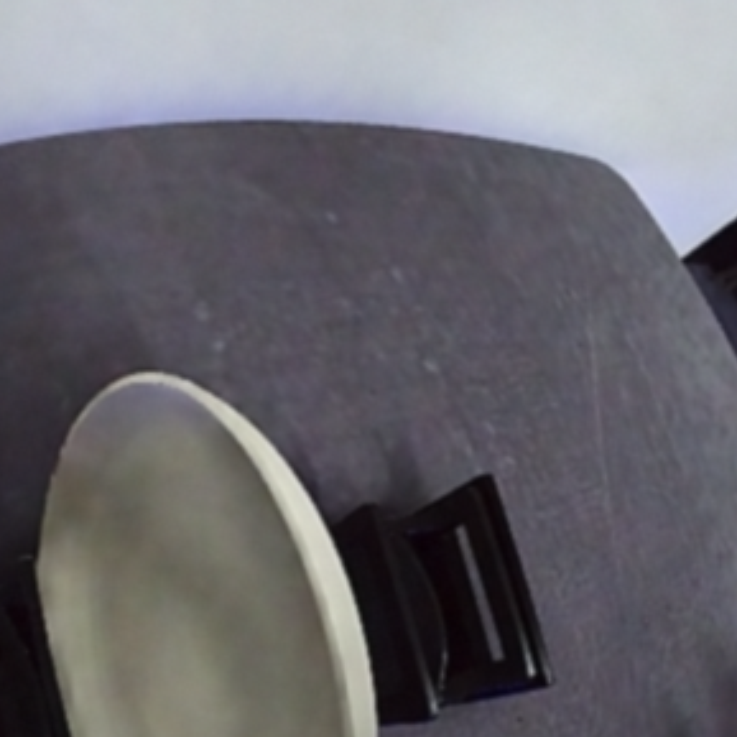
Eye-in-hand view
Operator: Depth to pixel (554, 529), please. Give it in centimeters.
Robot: 41.1 cm
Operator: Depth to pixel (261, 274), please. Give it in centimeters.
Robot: 41.2 cm
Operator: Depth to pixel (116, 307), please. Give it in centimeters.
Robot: 35.0 cm
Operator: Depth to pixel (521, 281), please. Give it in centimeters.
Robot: 54.4 cm
